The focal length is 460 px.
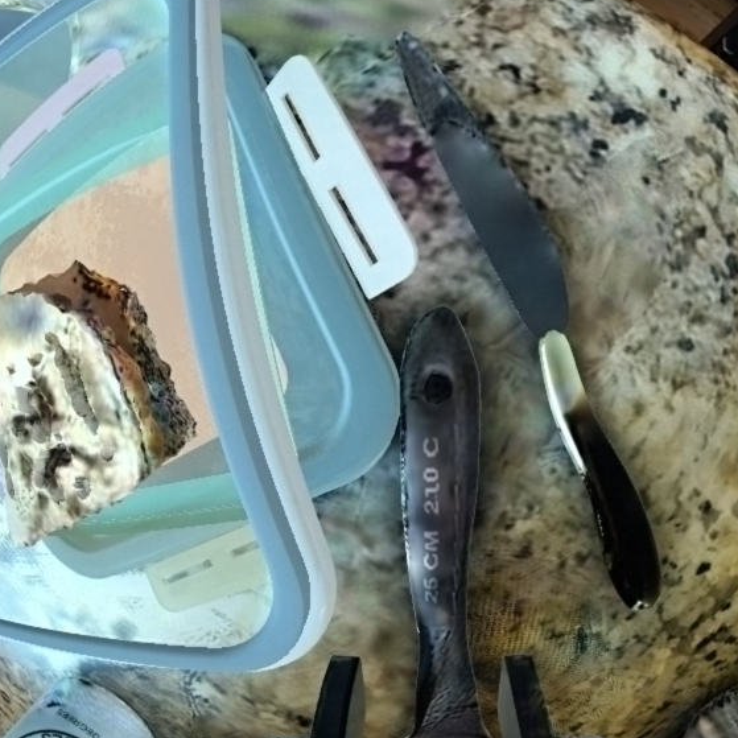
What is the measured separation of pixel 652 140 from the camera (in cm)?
12.1

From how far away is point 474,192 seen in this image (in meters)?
0.129

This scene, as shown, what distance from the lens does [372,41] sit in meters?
0.129

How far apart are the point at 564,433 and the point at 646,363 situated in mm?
38

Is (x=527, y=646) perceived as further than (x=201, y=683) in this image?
No

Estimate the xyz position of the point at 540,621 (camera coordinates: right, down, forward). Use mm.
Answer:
(62, 96, 146)

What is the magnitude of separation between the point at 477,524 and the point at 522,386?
0.049 meters

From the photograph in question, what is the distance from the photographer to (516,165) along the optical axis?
129 millimetres

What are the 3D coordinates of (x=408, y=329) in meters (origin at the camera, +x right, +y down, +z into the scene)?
(0.012, -0.012, 0.139)

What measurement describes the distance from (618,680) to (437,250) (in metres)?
0.193

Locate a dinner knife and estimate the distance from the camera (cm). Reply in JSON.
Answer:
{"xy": [489, 174], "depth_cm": 12.7}

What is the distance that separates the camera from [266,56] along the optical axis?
0.440 feet

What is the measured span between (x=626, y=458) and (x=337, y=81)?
161 millimetres

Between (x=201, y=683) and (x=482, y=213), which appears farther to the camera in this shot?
(x=201, y=683)

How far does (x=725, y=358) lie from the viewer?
0.126m

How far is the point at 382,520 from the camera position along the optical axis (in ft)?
0.484

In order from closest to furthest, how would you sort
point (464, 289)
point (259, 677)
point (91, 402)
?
point (91, 402) → point (464, 289) → point (259, 677)

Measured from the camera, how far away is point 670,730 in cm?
14.6
